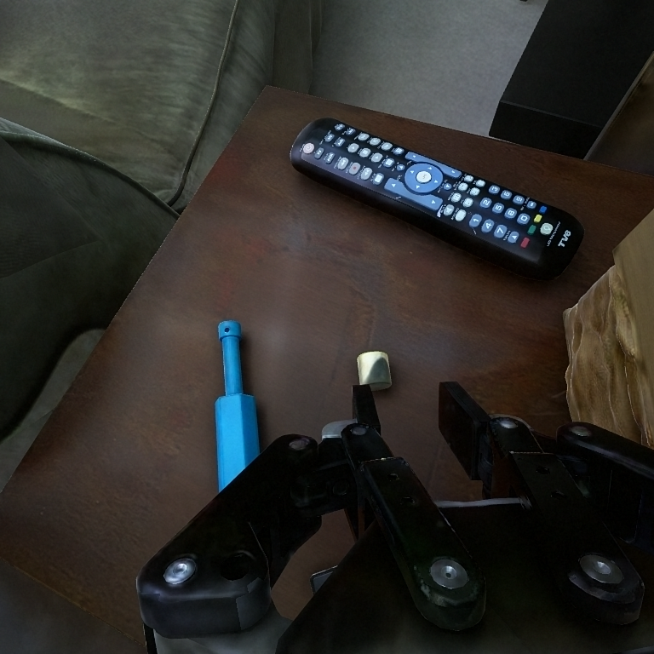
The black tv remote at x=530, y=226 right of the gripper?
Yes
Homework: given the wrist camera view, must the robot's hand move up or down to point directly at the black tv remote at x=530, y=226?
Up in the wrist-cam view.
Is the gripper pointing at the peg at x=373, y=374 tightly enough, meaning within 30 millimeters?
Yes
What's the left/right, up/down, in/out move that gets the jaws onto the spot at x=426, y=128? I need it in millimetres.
51 millimeters to the right, 147 millimeters up and 202 millimeters forward in the gripper frame.
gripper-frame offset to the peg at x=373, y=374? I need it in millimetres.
Using the gripper's own axes, the move from the fingertips to the peg at x=373, y=374 is 4 millimeters to the left, 11 millimeters down and 66 millimeters forward.
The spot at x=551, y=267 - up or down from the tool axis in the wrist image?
I'd say up.
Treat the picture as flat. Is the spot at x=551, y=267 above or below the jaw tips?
In the picture, the spot at x=551, y=267 is above the jaw tips.
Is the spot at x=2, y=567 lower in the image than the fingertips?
Yes.
